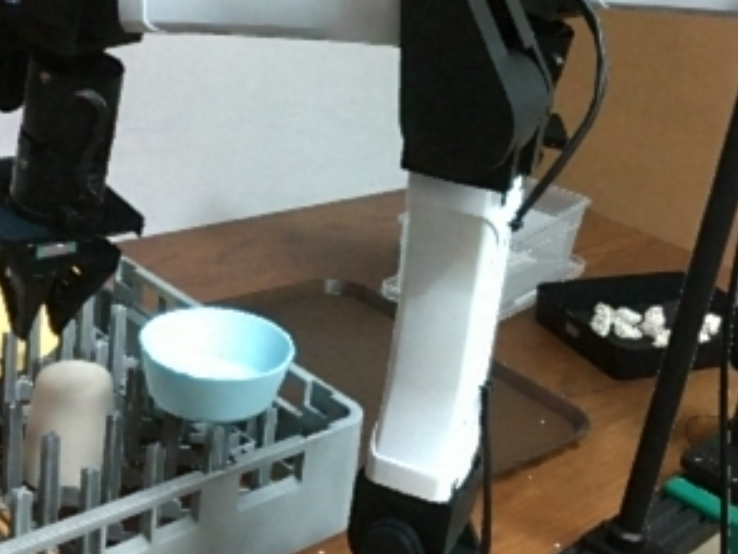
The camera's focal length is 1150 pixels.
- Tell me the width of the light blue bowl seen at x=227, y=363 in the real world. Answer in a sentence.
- The span of the light blue bowl seen at x=227, y=363 from edge to edge is 10.7 centimetres.
